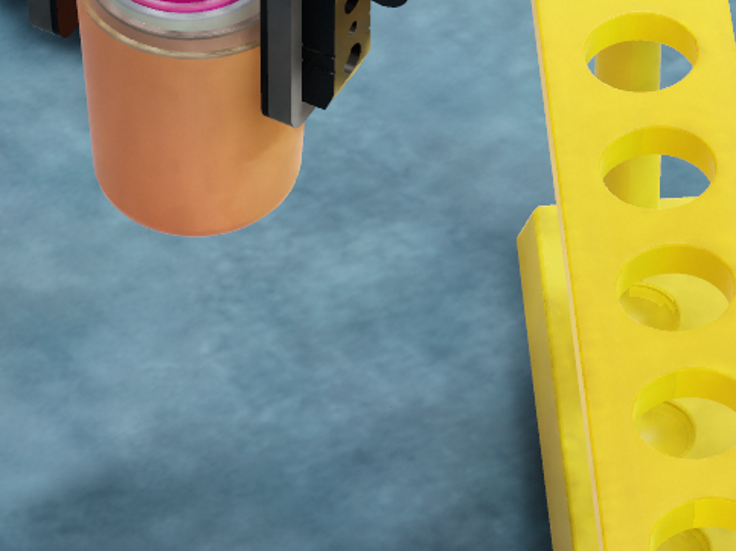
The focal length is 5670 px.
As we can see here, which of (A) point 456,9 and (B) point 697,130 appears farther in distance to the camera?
(A) point 456,9

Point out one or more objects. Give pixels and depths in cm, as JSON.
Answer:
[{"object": "peach cup", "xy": [206, 44], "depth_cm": 105.6}, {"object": "yellow test tube rack", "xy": [729, 489], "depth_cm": 102.1}, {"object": "orange cup", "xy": [204, 137], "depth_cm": 107.3}]

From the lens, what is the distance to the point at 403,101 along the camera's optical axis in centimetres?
121.5

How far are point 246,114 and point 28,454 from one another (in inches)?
4.36

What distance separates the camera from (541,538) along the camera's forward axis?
1.130m

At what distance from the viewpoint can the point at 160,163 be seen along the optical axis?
108.1 centimetres

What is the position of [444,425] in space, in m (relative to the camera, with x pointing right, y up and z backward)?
(0.015, -0.030, -1.151)

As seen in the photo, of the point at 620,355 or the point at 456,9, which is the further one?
the point at 456,9

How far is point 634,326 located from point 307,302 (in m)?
0.140

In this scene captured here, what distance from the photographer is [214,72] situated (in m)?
1.059

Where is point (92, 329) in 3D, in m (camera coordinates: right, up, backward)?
(-0.057, -0.011, -1.171)

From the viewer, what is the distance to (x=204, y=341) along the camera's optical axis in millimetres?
1168

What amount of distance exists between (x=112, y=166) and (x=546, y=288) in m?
0.112

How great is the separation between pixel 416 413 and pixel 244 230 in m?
0.063

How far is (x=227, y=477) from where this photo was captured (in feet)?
3.748

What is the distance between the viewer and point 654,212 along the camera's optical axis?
1070 mm

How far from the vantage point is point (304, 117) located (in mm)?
1072
